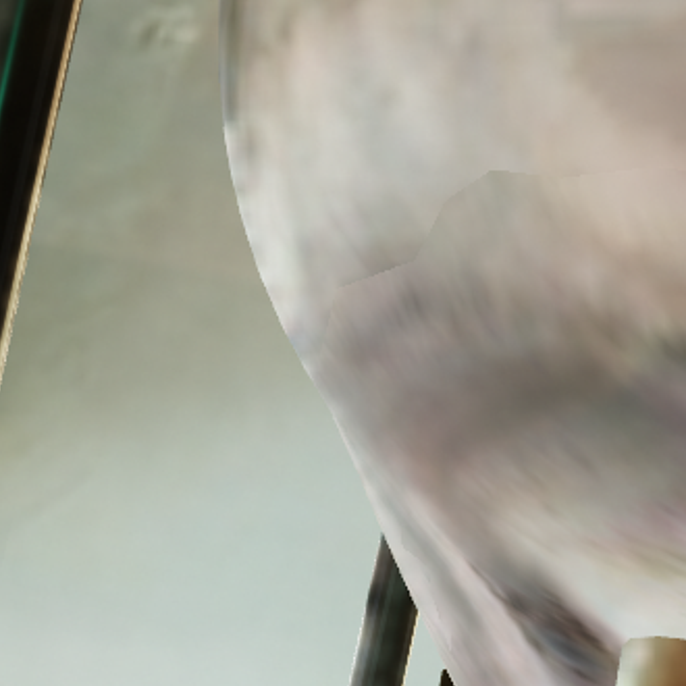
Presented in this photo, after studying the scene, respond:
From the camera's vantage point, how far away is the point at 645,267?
5.3 cm

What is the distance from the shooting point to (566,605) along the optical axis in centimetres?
8.9

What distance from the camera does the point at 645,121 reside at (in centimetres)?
5.0

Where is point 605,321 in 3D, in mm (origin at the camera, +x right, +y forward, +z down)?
(8, 56, -1)

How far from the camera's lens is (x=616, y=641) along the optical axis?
0.090 meters

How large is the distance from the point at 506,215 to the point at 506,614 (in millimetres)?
47

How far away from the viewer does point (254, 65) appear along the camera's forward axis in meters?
0.076

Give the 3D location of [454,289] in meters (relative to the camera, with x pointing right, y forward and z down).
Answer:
(0.004, 0.065, -0.002)

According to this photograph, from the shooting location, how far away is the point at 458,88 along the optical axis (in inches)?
2.25

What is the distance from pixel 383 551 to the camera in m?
0.461

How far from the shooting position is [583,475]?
2.70 inches

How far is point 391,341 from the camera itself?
0.244ft

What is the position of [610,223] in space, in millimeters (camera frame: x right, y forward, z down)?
(8, 53, -4)
